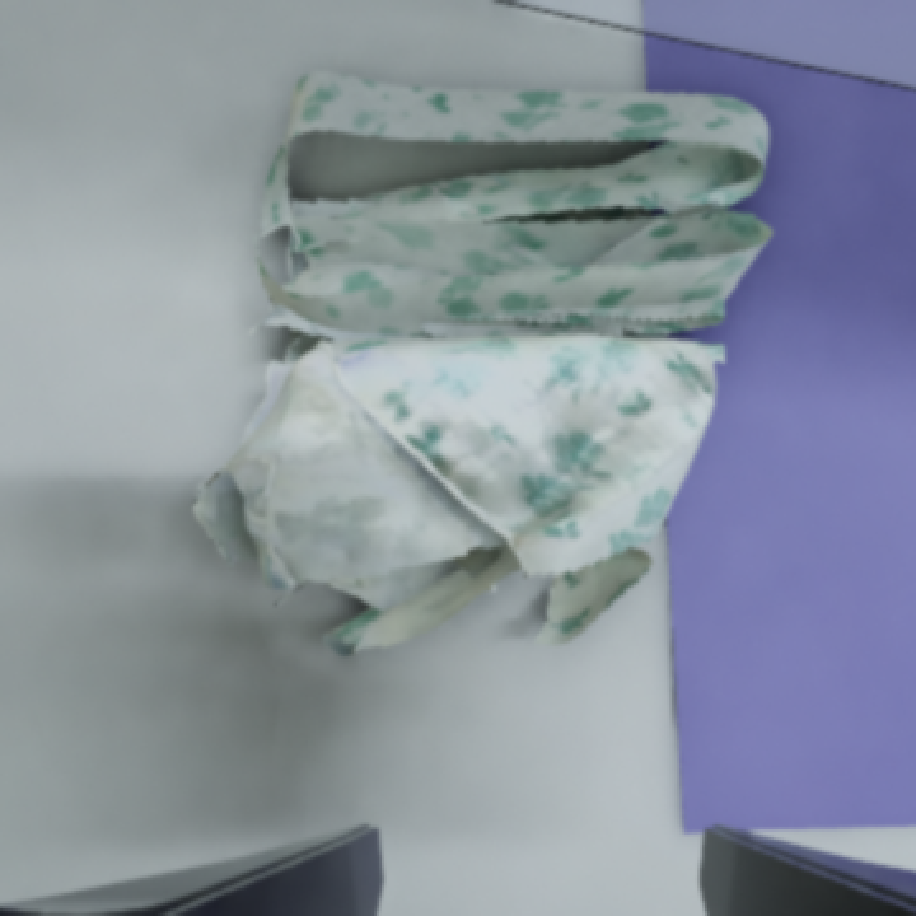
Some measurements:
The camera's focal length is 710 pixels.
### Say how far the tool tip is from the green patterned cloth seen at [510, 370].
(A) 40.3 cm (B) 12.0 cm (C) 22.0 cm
(B)

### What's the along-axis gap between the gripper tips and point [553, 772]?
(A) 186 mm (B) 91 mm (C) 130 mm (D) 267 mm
(C)

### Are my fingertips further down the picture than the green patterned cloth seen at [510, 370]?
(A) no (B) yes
(B)

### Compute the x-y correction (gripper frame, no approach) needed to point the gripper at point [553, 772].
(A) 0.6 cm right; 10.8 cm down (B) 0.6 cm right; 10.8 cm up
(A)

